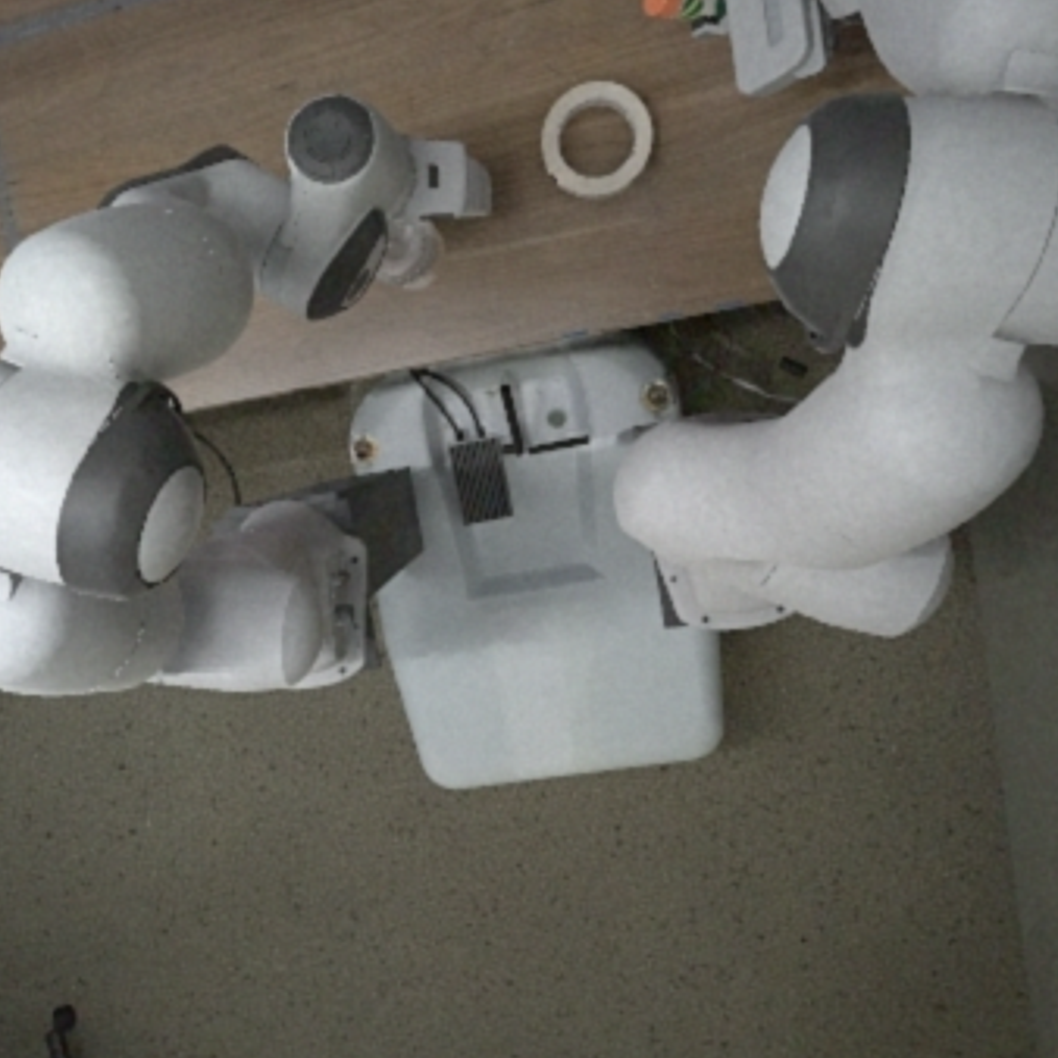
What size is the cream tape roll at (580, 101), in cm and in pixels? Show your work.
Physical span ~ 11.9 cm
Edge pixels: (596, 82), (596, 200)
Apparent span = 200 - 82 = 118 px
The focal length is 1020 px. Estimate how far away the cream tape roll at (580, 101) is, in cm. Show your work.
Depth = focal length * physical span / apparent span = 1020 * 11.9 / 118 = 102.9 cm
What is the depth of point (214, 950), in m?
2.249
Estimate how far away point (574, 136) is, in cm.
109.4
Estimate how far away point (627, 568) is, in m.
1.625
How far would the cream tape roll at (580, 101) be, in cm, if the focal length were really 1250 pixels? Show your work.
Depth = focal length * physical span / apparent span = 1250 * 11.9 / 118 = 126.1 cm
